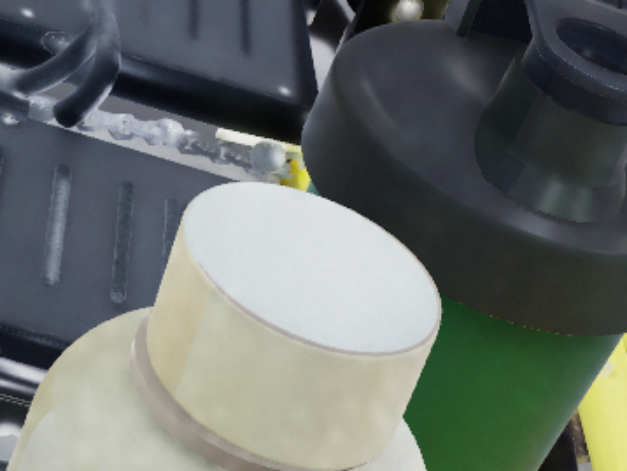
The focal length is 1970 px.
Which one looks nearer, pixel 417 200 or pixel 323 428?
pixel 323 428

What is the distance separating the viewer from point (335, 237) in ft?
1.044

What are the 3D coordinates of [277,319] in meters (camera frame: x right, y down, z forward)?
(-0.005, 0.012, 0.293)

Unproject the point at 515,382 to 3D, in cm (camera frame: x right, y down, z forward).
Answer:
(4.5, 3.3, 44.5)

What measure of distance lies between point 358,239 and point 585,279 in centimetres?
11.4

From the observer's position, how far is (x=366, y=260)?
0.316 meters

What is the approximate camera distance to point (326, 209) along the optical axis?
324 millimetres

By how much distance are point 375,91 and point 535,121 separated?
3.9cm

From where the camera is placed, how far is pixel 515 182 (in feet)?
1.364

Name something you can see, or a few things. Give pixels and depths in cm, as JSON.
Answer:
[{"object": "white bottle cap", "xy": [279, 344], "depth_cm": 29.2}, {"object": "dark grey shaker lid", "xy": [496, 177], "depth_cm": 41.7}]

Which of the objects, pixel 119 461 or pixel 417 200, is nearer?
pixel 119 461

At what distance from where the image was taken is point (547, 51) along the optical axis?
408mm

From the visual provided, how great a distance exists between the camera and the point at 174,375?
0.998 feet

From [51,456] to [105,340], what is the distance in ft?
0.082

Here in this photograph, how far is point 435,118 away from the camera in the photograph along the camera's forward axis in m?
0.427

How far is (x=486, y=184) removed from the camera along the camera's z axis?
16.42 inches

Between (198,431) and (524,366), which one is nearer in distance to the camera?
(198,431)
